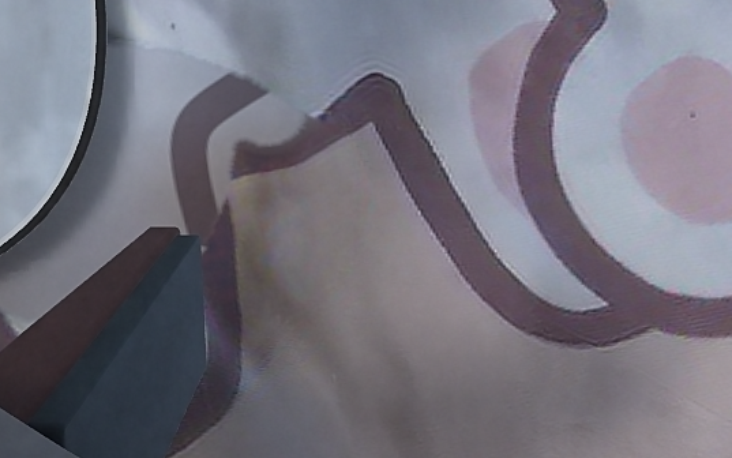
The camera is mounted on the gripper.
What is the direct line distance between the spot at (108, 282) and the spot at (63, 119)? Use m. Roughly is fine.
0.14 m
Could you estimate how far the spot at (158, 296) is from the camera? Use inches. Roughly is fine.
4 in
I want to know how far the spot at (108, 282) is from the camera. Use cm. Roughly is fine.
11 cm
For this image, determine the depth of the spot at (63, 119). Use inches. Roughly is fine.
10 in
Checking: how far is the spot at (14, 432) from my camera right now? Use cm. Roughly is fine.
6 cm
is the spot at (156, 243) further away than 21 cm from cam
no
